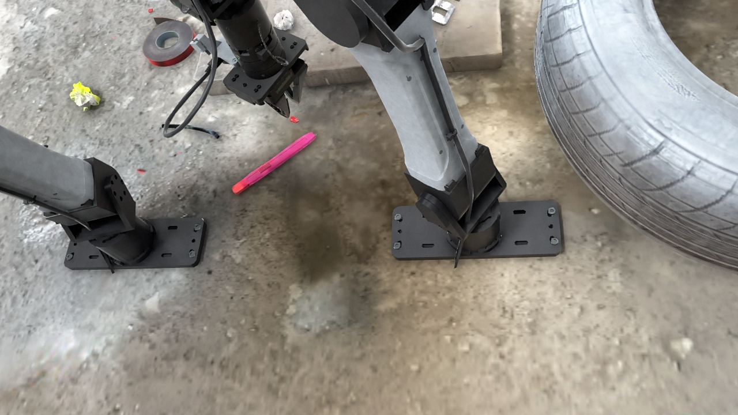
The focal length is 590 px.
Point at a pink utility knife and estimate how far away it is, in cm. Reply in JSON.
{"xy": [278, 158], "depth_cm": 83.3}
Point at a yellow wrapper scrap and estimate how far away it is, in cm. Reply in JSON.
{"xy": [86, 100], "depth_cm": 94.2}
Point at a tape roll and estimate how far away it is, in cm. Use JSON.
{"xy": [159, 57], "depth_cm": 96.2}
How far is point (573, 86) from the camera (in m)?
0.607
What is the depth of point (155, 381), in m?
0.727
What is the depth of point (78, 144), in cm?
93.3
